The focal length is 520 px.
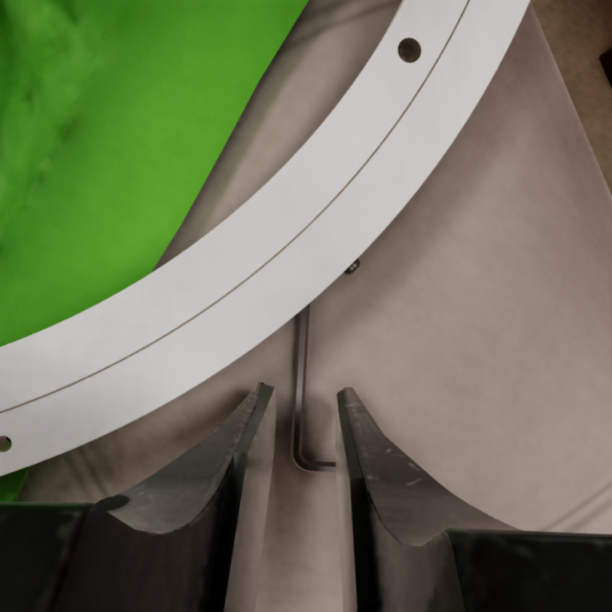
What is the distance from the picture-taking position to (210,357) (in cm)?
12.3

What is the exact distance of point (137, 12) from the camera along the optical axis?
0.150 meters

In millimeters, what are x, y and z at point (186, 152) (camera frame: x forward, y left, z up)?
(150, 34, 44)

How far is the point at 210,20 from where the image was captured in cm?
14.8

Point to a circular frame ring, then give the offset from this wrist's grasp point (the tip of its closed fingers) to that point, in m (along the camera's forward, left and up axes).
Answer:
[293,246], offset (-0.021, 0.002, 0.035)

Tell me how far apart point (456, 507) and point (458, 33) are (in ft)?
0.354

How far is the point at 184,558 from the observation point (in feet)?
0.209

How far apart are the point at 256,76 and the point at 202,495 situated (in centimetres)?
11.5

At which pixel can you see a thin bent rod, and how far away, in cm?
[296, 407], 15.9 cm

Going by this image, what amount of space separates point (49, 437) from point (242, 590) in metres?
0.056

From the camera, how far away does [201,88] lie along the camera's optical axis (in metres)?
0.149

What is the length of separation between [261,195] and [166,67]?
0.059 m

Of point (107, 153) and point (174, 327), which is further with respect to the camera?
point (107, 153)

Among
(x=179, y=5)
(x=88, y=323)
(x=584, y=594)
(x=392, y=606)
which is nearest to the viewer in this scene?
(x=584, y=594)

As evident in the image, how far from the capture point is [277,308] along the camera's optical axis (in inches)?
4.90

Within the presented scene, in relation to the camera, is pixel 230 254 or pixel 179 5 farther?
pixel 179 5

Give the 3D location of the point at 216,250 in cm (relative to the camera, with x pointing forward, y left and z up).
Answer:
(12.2, 2.1, 1.3)

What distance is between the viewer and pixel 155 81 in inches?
5.95

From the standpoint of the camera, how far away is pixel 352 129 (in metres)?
0.124
